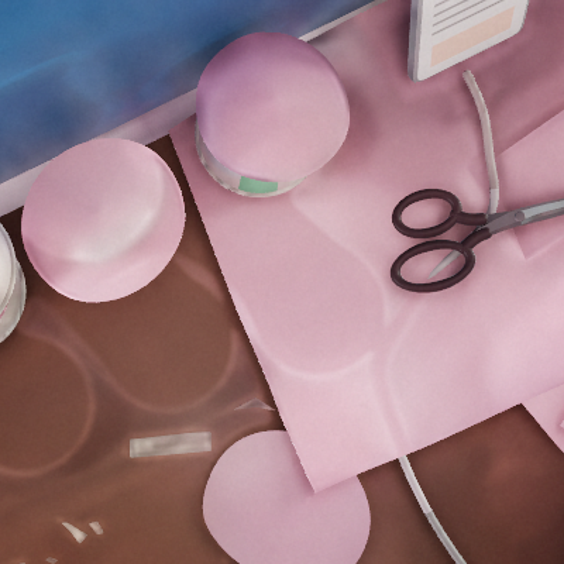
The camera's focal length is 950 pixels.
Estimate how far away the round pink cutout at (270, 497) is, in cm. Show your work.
Real span ≈ 9.0 cm
Edges: (203, 497), (366, 497)
Apparent span = 366 - 203 = 163 px
Depth = focal length × real span / apparent span = 950 × 9.0 / 163 = 52.5 cm
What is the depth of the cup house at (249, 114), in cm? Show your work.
Real span ≈ 7.5 cm
Edges: (196, 114), (349, 114)
Apparent span = 349 - 196 = 153 px
Depth = focal length × real span / apparent span = 950 × 7.5 / 153 = 46.6 cm
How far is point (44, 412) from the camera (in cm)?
53.2
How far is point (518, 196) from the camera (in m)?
0.53
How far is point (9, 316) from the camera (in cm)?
52.2
